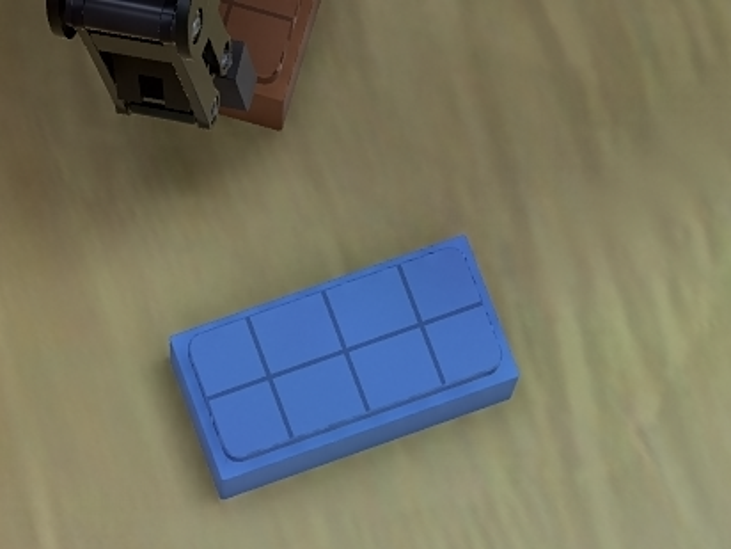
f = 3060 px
Question: The long blue brick seen at 297,391 — how long is it? Tell me briefly.
Answer: Approximately 64 millimetres.

Question: Compared to 25 millimetres, is the long blue brick seen at 297,391 wider? (yes/no)
Answer: yes

